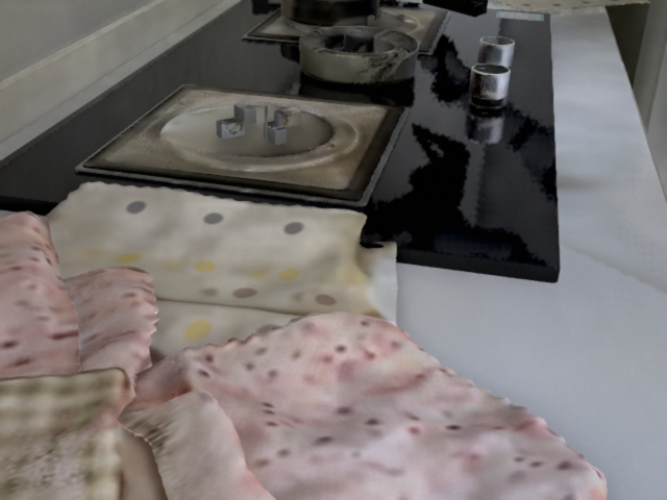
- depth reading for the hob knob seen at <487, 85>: 80.6 cm
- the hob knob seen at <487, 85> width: 3.6 cm
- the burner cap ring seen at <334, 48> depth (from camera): 93.3 cm
